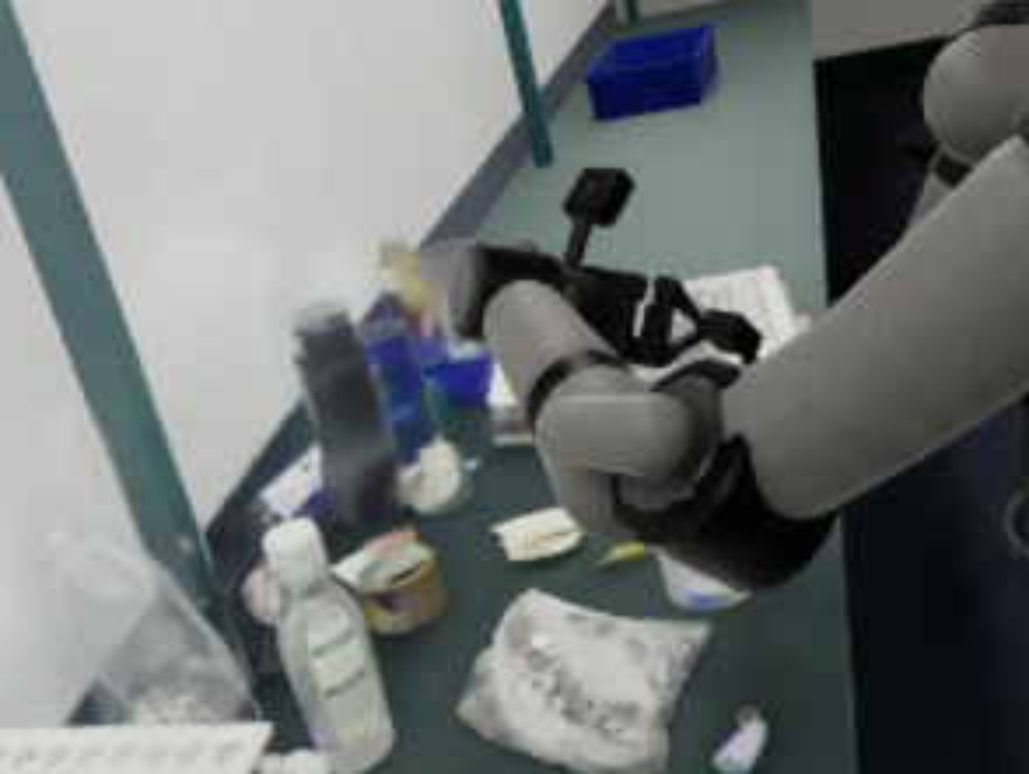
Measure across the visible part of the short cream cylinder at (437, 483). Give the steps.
Actual size ≈ 8.2 cm
Edge pixels: (426, 445), (445, 511)
Apparent size = sqrt((445 - 426)^2 + (511 - 445)^2) = 69 px
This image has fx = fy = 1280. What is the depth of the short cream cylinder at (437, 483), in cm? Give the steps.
Depth = focal length * actual size / apparent size = 1280 * 8.2 / 69 = 152.1 cm
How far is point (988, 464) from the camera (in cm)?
267.8
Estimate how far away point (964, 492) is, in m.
2.602
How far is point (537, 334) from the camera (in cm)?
71.2
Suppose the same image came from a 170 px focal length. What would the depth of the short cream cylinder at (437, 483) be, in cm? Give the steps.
Depth = focal length * actual size / apparent size = 170 * 8.2 / 69 = 20.2 cm
